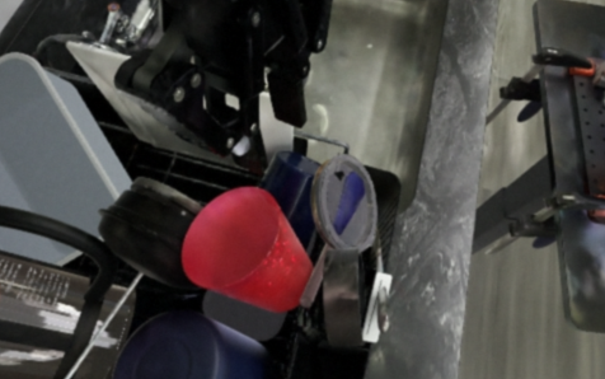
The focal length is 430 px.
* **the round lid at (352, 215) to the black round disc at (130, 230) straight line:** 18 cm
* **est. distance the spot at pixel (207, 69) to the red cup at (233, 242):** 17 cm
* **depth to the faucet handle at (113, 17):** 59 cm
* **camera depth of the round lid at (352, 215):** 39 cm
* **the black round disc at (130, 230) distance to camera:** 31 cm
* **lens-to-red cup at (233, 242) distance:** 35 cm
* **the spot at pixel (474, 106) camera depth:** 64 cm
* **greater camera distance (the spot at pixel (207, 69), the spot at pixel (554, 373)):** The spot at pixel (554, 373)
